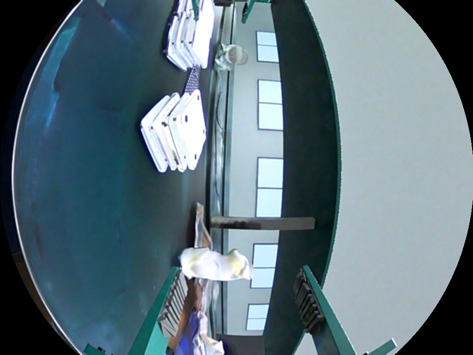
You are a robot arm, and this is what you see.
Which gripper-frame move puts the fingers right at the white tray at (197, 40)? Use centimeters. Format: JSON Positive means left and up and forward. Answer: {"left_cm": 8.5, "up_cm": 31.2, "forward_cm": 23.8}
In the wrist camera, up or down from the end effector centerline, how far is the spot at (147, 142)? Use centimeters. Format: JSON Positive means up. Answer: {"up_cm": 9.3}
Could you tell me how far to the left or right the spot at (83, 170) is from the fingers? Use centimeters. Format: JSON Positive means left. Answer: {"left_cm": 17.6}
Tool tip moves 20 centimeters along its heading. Still short of the spot at (128, 235) afterwards? Format: JSON Answer: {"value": false}
Given the gripper's current pointing direction, how far ahead of the fingertips is the spot at (147, 142)? Use centimeters. Format: JSON Answer: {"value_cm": 17.4}
in gripper frame, up/down to the spot at (83, 170)? Use centimeters. Format: JSON Count up as positive. Answer: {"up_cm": 7.2}
right of the claw: the spot at (128, 235)? Format: JSON Answer: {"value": false}
How much further along its pointing direction must the tool tip go to reach the level of the spot at (83, 170)? Use centimeters. Format: JSON Answer: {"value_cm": 4.9}
